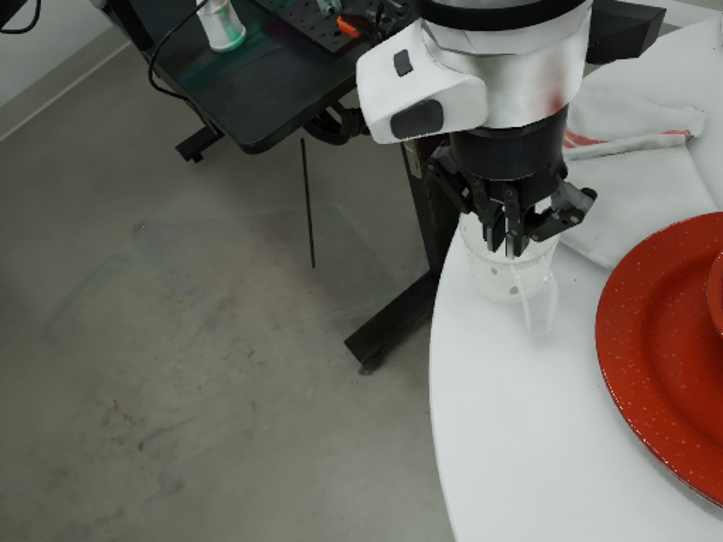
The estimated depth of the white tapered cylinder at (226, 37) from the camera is 27.6 inches.
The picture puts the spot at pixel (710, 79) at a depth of 23.2 inches.
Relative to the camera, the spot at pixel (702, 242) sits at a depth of 18.2 inches.
